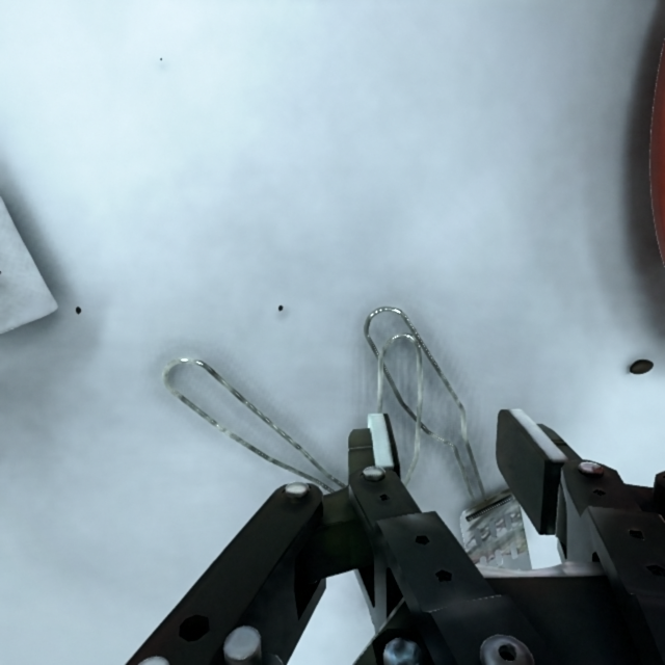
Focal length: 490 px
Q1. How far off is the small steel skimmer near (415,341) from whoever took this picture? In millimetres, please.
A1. 177

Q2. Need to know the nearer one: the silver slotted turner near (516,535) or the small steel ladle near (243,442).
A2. small steel ladle

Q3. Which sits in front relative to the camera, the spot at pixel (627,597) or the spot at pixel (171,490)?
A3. spot at pixel (627,597)

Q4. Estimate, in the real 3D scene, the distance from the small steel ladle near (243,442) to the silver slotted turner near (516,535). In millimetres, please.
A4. 141

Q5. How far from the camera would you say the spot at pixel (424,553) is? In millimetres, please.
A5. 84

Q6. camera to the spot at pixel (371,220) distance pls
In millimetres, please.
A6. 168

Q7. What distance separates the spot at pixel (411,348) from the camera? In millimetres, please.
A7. 188

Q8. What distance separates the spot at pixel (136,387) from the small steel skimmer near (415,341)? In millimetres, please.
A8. 101

